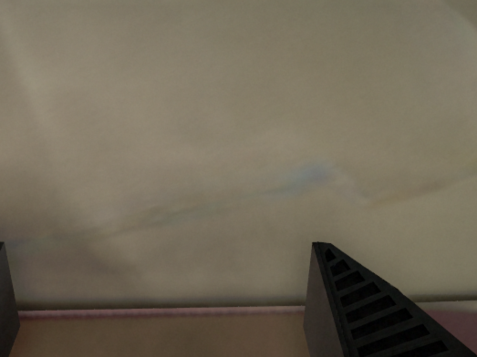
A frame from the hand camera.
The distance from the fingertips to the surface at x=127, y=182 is 3 cm.
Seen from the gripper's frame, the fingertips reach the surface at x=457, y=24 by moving 8 cm right, 5 cm up and 5 cm forward.
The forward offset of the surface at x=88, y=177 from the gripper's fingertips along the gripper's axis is 3 cm.
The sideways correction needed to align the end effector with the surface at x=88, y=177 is 2 cm left.
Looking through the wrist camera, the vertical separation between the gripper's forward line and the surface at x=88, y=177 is 1 cm up.
